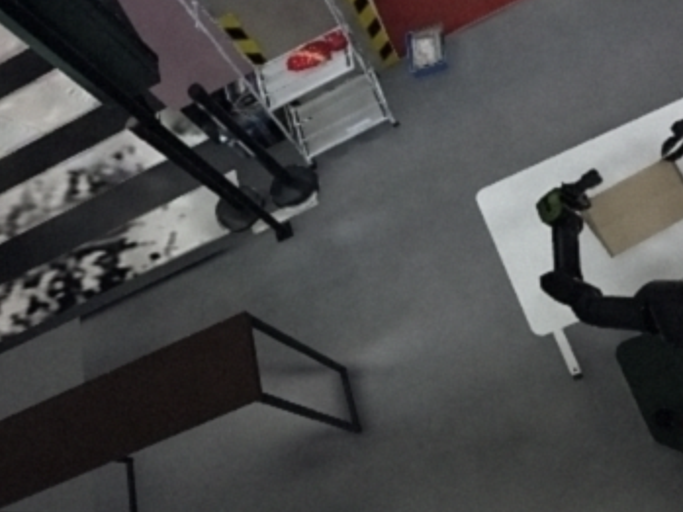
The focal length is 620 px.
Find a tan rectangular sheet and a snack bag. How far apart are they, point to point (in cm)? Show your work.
Tan rectangular sheet: pixel (644, 194), depth ≈ 206.0 cm
Snack bag: pixel (312, 49), depth ≈ 316.8 cm
Gap in the image plane ≈ 158.4 cm
Depth gap = 316.8 - 206.0 = 110.8 cm
Total distance = √(gap in the image plane² + depth gap²) = √(158.4² + 110.8²) = 193.3 cm
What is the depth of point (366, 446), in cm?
290.4
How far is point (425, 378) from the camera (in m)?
2.93
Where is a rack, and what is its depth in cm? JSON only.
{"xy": [341, 120], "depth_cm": 352.7}
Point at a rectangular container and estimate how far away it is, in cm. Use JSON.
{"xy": [439, 36], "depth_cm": 350.2}
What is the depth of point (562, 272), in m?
1.66
